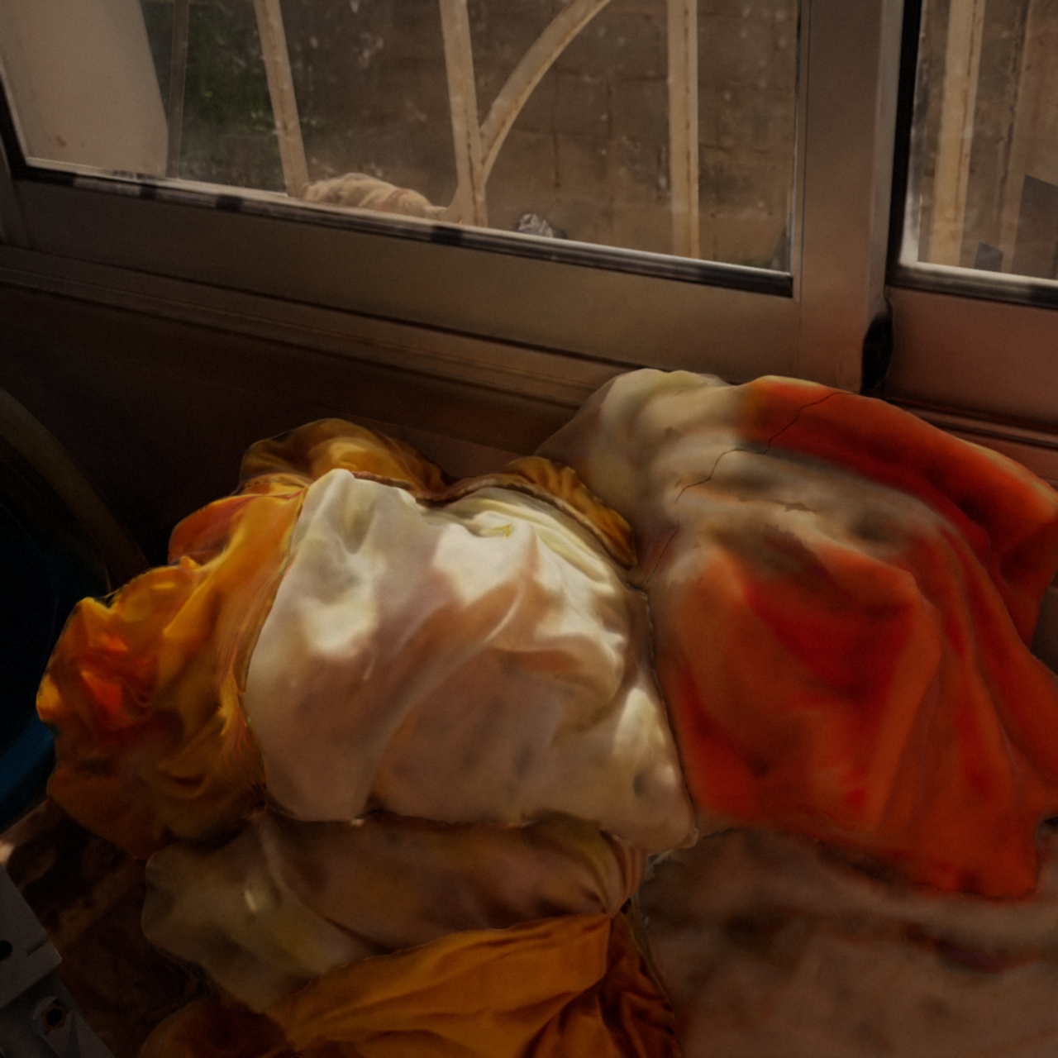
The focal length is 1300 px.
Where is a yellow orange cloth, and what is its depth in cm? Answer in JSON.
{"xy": [168, 706], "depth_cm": 51.5}
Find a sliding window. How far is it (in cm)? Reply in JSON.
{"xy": [434, 340], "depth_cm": 66.6}
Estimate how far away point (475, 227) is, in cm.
63.3
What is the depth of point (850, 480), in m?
0.477
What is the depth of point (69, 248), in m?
0.818
